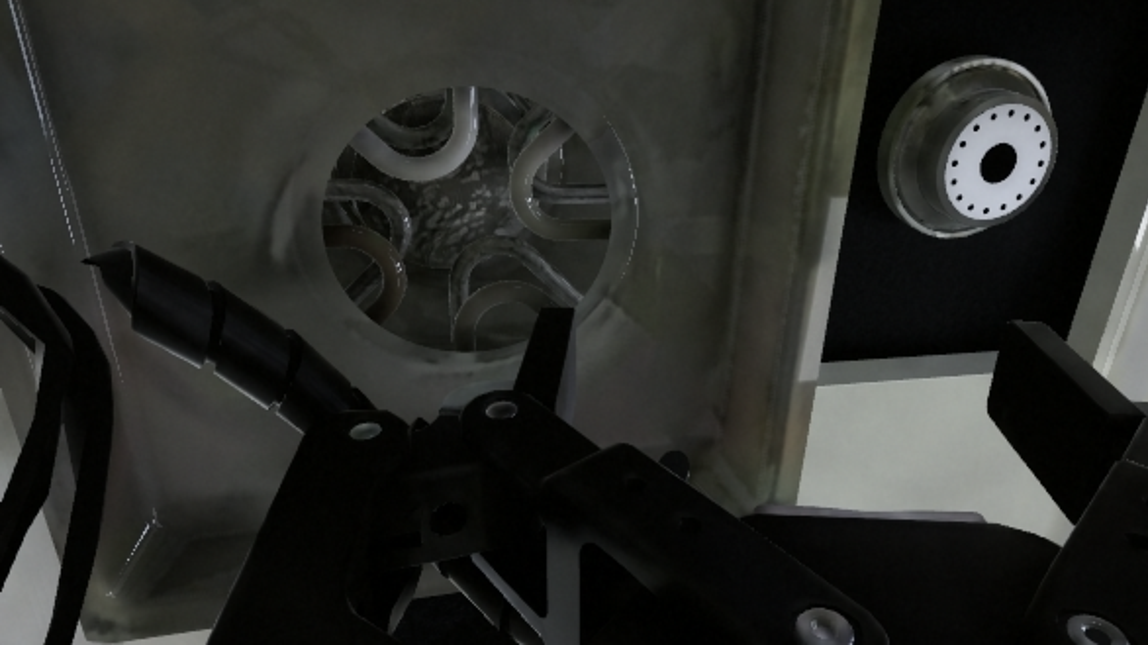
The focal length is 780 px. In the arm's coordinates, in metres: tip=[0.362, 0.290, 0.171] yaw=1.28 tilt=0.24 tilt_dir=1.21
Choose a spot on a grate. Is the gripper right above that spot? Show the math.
Grate: pixel (465, 144)
Going straight down, the gripper lands at: (678, 220)
Gap right in the image ~ -0.062 m
Gap up in the image ~ 0.025 m
Image right, in the arm's axes = (cos(yaw), sin(yaw)) = (cos(1.28), sin(1.28)) = (0.287, 0.958)
Image up, in the arm's axes = (-sin(yaw), cos(yaw)) = (-0.958, 0.287)
Move = gap right * image right + gap up * image up = -0.062 * (0.287, 0.958) + 0.025 * (-0.958, 0.287) = (-0.042, -0.052) m
Goal = tip + move = (0.362, 0.290) + (-0.042, -0.052) = (0.320, 0.238) m
Length of the move = sqrt((-0.042)**2 + (-0.052)**2) = 0.067 m
Lined up (within 0.02 m)? 0.067 >= 0.02, so no
